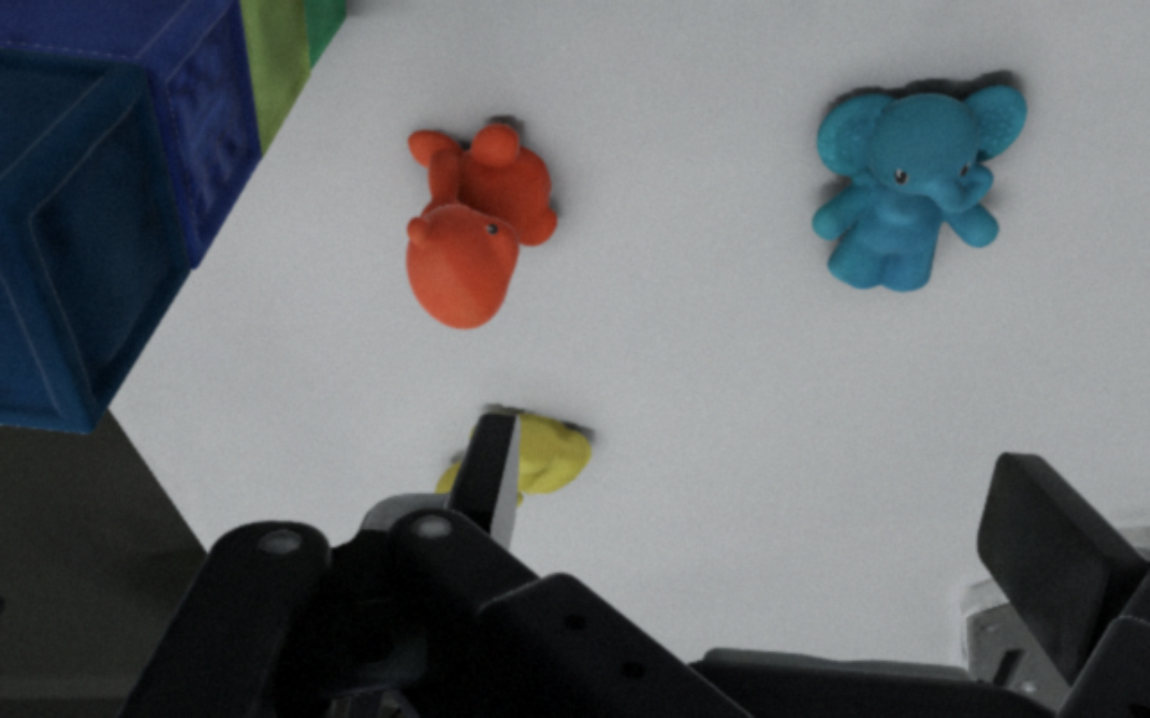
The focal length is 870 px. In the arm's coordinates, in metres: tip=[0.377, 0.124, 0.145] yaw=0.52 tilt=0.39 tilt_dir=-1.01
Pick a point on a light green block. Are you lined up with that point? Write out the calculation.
Light green block: at (274, 40)
Going straight down, the gripper lands at: (687, 15)
Gap right in the picture: about -0.126 m
Gap up in the picture: about 0.019 m, ignoring height (the point only appears below the landing spot because of the viewpoint)
Picture right, in the arm's axes = (cos(yaw), sin(yaw)) = (cos(0.52), sin(0.52)) = (0.868, 0.497)
Picture up, in the arm's axes = (-sin(yaw), cos(yaw)) = (-0.497, 0.868)
Move = gap right * picture right + gap up * picture up = -0.126 * (0.868, 0.497) + 0.019 * (-0.497, 0.868) = (-0.119, -0.046) m
New position = tip + move = (0.377, 0.124) + (-0.119, -0.046) = (0.258, 0.078) m
Length of the move = sqrt((-0.119)^2 + (-0.046)^2) = 0.128 m
Lined up (within 0.02 m)? 0.128 >= 0.02, so no
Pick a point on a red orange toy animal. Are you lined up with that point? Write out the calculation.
Red orange toy animal: at (468, 236)
Going straight down, the gripper lands at: (687, 15)
Gap right in the picture: about -0.077 m
Gap up in the picture: about -0.060 m
Picture right, in the arm's axes = (cos(yaw), sin(yaw)) = (cos(0.52), sin(0.52)) = (0.868, 0.497)
Picture up, in the arm's axes = (-sin(yaw), cos(yaw)) = (-0.497, 0.868)
Move = gap right * picture right + gap up * picture up = -0.077 * (0.868, 0.497) + (-0.060) * (-0.497, 0.868) = (-0.037, -0.090) m
New position = tip + move = (0.377, 0.124) + (-0.037, -0.090) = (0.340, 0.034) m
Length of the move = sqrt((-0.037)^2 + (-0.090)^2) = 0.097 m
Lined up (within 0.02 m)? 0.097 >= 0.02, so no
